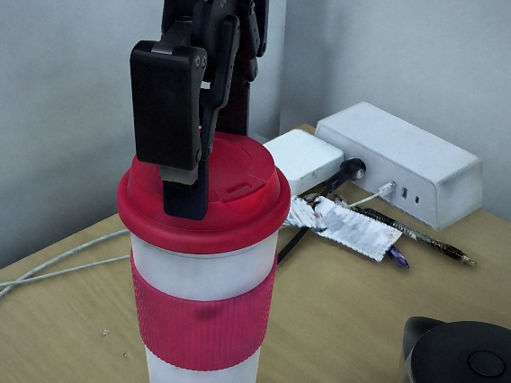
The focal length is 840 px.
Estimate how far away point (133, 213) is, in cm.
43.9
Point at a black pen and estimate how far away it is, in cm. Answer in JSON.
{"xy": [430, 240], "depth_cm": 84.4}
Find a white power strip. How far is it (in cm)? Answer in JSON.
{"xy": [415, 164], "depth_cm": 87.6}
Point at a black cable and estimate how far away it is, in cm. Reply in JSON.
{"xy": [286, 252], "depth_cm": 82.5}
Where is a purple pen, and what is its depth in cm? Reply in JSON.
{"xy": [399, 258], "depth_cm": 81.7}
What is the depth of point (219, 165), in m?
0.46
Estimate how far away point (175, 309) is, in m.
0.46
